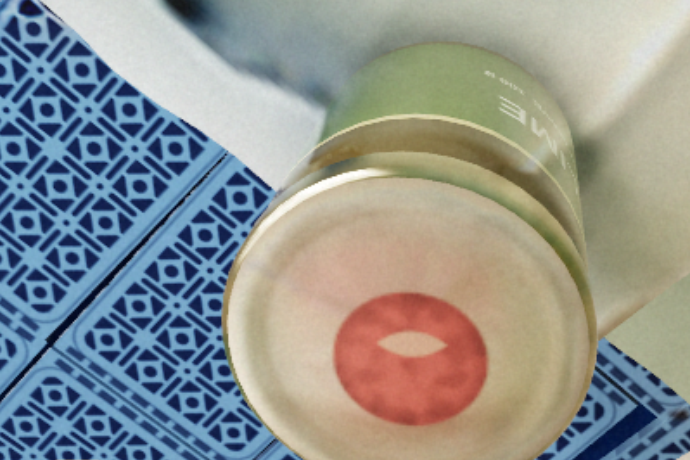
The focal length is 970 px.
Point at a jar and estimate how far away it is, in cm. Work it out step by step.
Location: (469, 365)
Opposite edges: (223, 295), (585, 247)
Apparent size = √((585 − 223)² + (295 − 247)²) = 365 px
Physical size ≈ 4.6 cm
Distance = focal length × physical size / apparent size = 970 × 4.6 / 365 = 12.2 cm
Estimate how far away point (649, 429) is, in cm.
128.8
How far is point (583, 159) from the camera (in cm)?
18.3
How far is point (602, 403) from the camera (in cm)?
127.5
